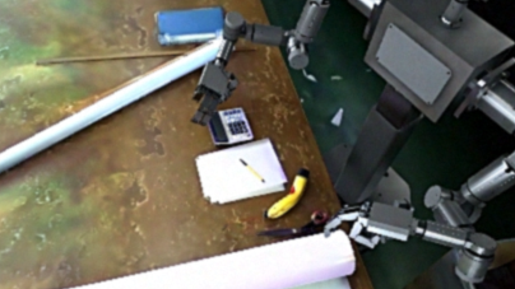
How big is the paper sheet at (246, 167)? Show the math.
Physical span ≈ 28.6 cm
Edge pixels: (205, 179), (277, 159)
Span in the image = √((277 - 205)² + (179 - 159)²) = 75 px
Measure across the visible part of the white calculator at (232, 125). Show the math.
Physical span ≈ 16.1 cm
Edge pixels: (210, 131), (248, 122)
Span in the image = √((248 - 210)² + (131 - 122)²) = 39 px
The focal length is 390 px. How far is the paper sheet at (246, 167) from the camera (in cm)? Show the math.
Depth = focal length × physical span / span in the image = 390 × 28.6 / 75 = 148.7 cm
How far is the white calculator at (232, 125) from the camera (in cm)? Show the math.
Depth = focal length × physical span / span in the image = 390 × 16.1 / 39 = 161.0 cm
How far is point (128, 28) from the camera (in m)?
1.80
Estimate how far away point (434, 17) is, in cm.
106.3
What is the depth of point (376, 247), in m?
2.25
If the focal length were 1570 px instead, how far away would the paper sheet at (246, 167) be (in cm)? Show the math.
Depth = focal length × physical span / span in the image = 1570 × 28.6 / 75 = 598.7 cm
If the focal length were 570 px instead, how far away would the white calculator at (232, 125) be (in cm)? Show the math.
Depth = focal length × physical span / span in the image = 570 × 16.1 / 39 = 235.3 cm
